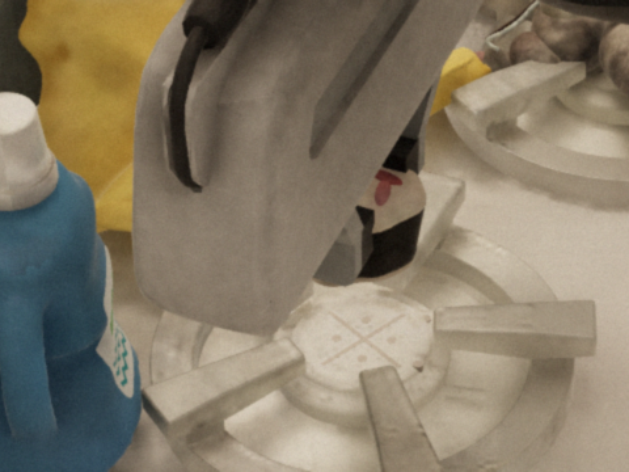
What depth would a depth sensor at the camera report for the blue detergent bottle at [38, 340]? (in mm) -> about 612 millimeters
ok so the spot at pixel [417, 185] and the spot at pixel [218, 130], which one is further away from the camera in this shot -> the spot at pixel [417, 185]
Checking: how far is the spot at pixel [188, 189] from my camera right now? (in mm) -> about 523 millimeters
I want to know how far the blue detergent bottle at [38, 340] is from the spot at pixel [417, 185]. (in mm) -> about 115 millimeters
